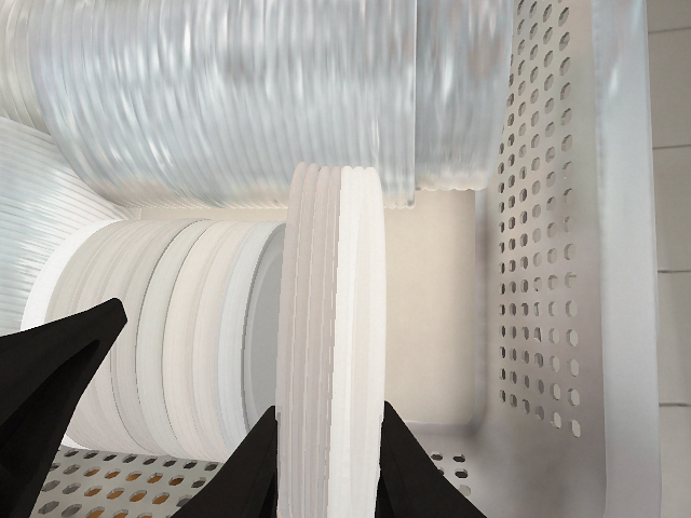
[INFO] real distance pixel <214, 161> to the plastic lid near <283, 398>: 13.9 centimetres
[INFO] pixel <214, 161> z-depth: 20.4 centimetres
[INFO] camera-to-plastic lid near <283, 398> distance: 9.7 centimetres
